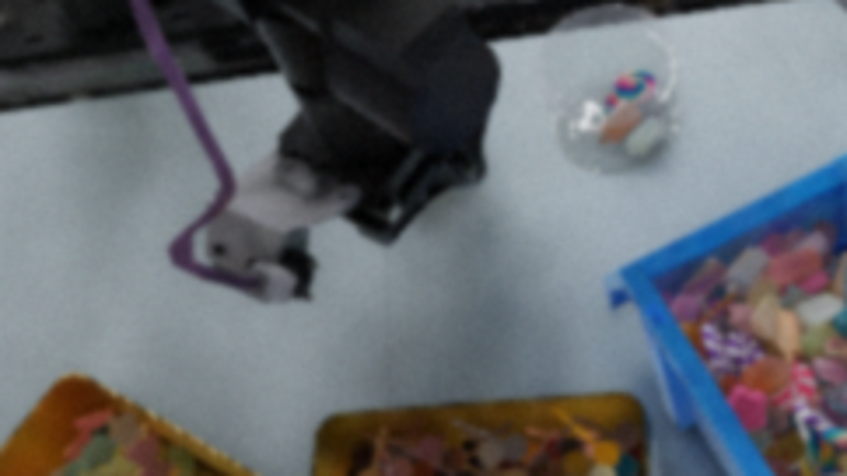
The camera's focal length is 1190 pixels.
Q: Not the length, the width: how wide is the clear jar? In inches, please.
A: 3.1 inches
Q: What's the depth to the clear jar? In inches, please.
A: 27.5 inches
